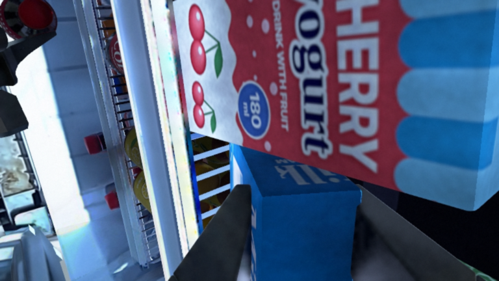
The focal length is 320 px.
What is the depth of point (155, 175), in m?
0.137
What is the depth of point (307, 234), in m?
0.073
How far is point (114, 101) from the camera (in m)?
0.346
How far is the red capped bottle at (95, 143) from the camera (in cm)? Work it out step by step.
Physical size ≈ 3.0 cm
Endpoints: (92, 134), (98, 152)
Size in the image = sqrt((98 - 92)^2 + (152 - 134)^2) = 19 px
Distance from the camera = focal length * physical size / size in the image = 320 * 3.0 / 19 = 50.5 cm
